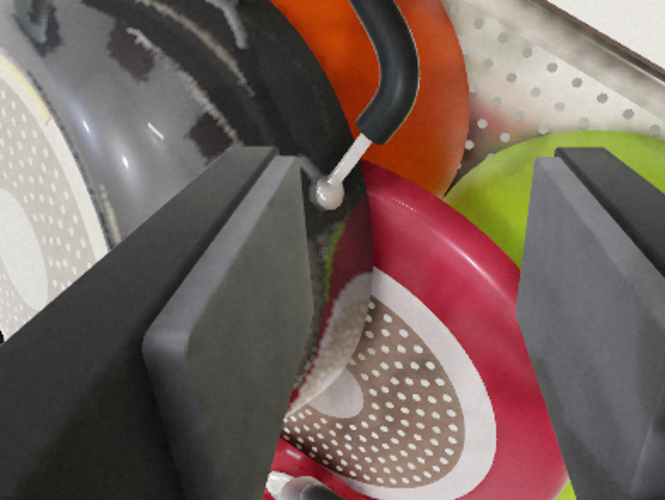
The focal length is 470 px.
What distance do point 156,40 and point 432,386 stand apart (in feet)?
0.592

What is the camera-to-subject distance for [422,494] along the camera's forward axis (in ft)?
0.905

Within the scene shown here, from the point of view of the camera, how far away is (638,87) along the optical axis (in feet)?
0.388

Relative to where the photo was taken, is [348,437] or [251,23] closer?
[251,23]

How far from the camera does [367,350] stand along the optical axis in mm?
232

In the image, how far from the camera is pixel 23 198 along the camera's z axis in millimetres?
191

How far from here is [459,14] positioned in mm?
241

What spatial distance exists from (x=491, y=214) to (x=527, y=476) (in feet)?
0.412

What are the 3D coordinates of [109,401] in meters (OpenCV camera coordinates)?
(-0.013, 0.009, 0.031)

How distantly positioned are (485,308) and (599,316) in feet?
0.491

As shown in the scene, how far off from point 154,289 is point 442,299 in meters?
0.166

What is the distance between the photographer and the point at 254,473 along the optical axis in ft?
0.162

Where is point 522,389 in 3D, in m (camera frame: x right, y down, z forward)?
(0.081, 0.059, 0.196)

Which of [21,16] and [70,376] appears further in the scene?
[21,16]

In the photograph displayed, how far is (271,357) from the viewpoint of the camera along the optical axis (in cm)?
5.4

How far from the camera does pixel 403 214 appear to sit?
18.2 centimetres

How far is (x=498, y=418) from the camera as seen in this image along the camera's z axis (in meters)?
0.212

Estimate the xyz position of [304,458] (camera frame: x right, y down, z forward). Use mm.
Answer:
(-14, 124, 306)

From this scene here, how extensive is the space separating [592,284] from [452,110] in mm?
226

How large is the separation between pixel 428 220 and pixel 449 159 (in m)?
0.100

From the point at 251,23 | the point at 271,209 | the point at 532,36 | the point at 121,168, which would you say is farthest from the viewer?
the point at 251,23

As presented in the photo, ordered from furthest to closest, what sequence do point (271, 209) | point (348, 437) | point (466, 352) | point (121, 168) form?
point (348, 437), point (466, 352), point (121, 168), point (271, 209)

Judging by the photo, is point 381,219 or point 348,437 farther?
point 348,437
